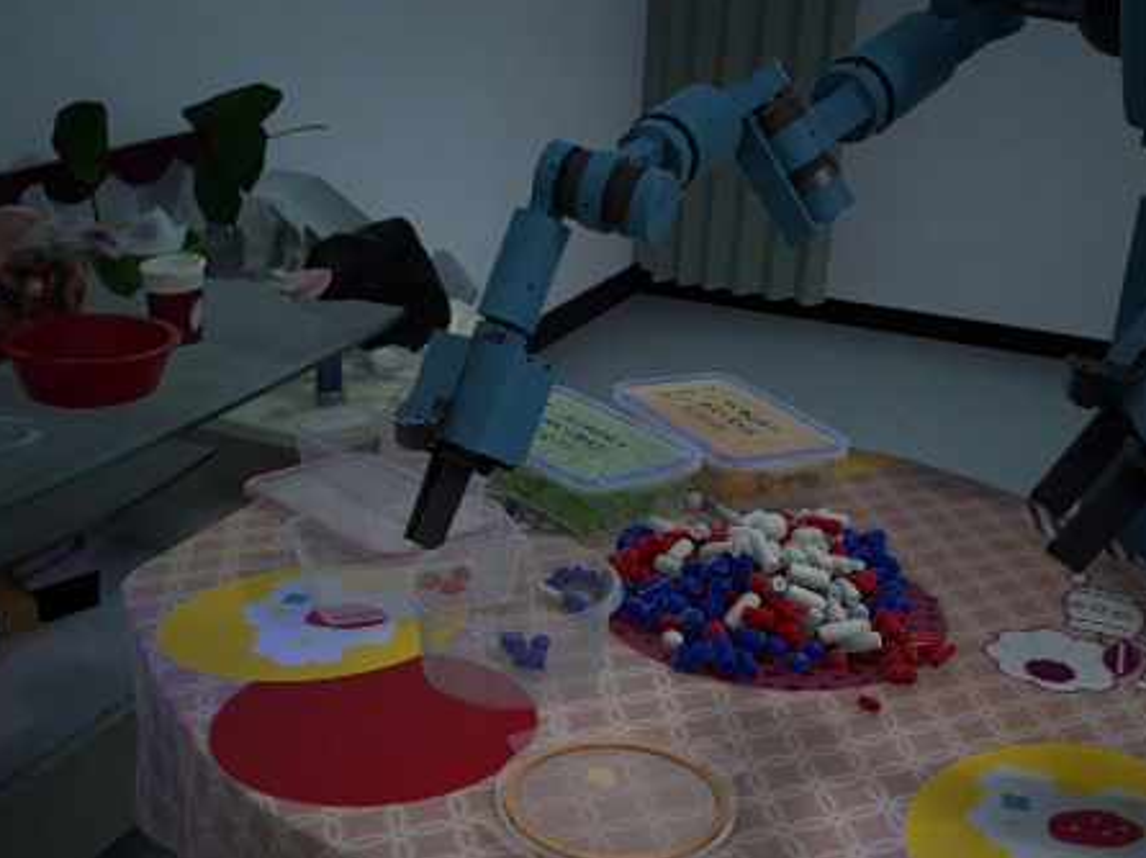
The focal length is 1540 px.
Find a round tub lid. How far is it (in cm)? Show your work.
Location: (576, 792)
Edges: (496, 785), (734, 814)
Size in pixels = √((734 − 496)² + (814 − 785)²) = 240 px
True size ≈ 15.3 cm
Depth = focal length × true size ÷ size in pixels = 1540 × 15.3 ÷ 240 = 98.2 cm
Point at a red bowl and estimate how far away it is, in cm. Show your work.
Location: (137, 358)
Edges: (10, 360), (166, 360)
Size in pixels = 166 − 10 = 156 px
True size ≈ 14.7 cm
Depth = focal length × true size ÷ size in pixels = 1540 × 14.7 ÷ 156 = 145.1 cm
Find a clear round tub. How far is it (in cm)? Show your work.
Location: (510, 651)
Edges: (418, 621), (608, 621)
Size in pixels = 608 − 418 = 190 px
True size ≈ 13.3 cm
Depth = focal length × true size ÷ size in pixels = 1540 × 13.3 ÷ 190 = 107.8 cm
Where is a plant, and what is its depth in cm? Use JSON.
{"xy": [237, 132], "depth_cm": 212.9}
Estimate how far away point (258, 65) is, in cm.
247.7
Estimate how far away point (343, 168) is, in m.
2.78
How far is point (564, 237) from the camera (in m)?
1.21
